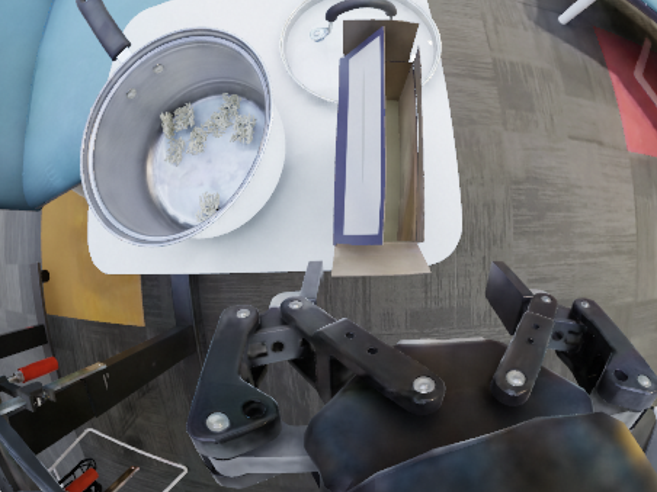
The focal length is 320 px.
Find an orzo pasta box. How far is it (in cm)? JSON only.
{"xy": [396, 206], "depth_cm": 22.2}
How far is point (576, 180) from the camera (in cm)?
91.5
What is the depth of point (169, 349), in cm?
70.2
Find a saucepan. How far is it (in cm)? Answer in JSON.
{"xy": [242, 174], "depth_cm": 28.6}
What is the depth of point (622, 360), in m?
0.08
